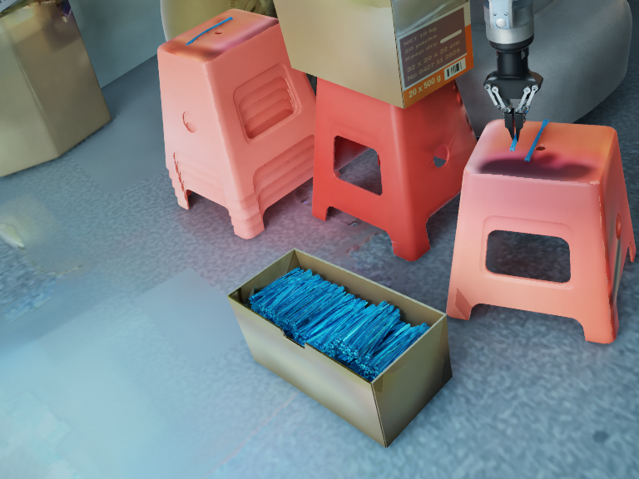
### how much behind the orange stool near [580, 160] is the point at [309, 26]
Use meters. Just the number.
0.24

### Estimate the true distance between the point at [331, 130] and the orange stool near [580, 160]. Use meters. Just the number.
0.57

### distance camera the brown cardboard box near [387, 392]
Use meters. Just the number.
1.32

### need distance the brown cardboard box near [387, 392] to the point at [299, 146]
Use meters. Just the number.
0.79

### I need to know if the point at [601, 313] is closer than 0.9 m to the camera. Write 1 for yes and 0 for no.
0

